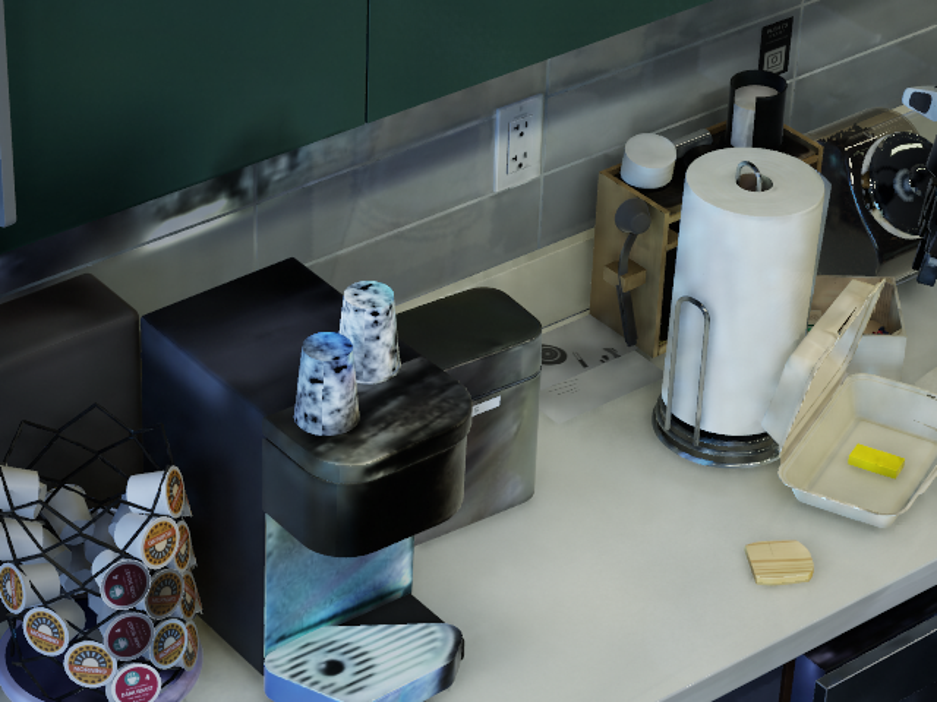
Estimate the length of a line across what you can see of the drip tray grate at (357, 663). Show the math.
True size ≈ 18.7 cm
Edge pixels: (265, 666), (452, 660)
Size in pixels = sqrt((452 - 265)^2 + (666 - 660)^2) = 187 px
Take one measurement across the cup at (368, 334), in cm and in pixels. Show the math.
True size ≈ 9.9 cm
Edge pixels: (363, 281), (374, 382)
Size in pixels = sqrt((374 - 363)^2 + (382 - 281)^2) = 102 px
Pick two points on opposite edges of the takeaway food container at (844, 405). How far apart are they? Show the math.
True size ≈ 22.3 cm
Edge pixels: (811, 330), (894, 519)
Size in pixels = sqrt((894 - 811)^2 + (519 - 330)^2) = 206 px
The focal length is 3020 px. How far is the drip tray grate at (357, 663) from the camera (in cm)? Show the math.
Distance = focal length * true size / size in pixels = 3020 * 18.7 / 187 = 302.0 cm
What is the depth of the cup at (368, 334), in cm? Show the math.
Distance = focal length * true size / size in pixels = 3020 * 9.9 / 102 = 293.1 cm
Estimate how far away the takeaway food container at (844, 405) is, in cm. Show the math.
Distance = focal length * true size / size in pixels = 3020 * 22.3 / 206 = 326.9 cm
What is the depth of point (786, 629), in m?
3.14
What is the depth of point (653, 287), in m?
3.49
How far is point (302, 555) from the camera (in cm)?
298.0
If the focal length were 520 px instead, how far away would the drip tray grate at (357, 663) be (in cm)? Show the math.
Distance = focal length * true size / size in pixels = 520 * 18.7 / 187 = 52.0 cm
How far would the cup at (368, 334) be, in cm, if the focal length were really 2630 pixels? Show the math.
Distance = focal length * true size / size in pixels = 2630 * 9.9 / 102 = 255.3 cm
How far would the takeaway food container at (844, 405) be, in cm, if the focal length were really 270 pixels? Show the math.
Distance = focal length * true size / size in pixels = 270 * 22.3 / 206 = 29.2 cm
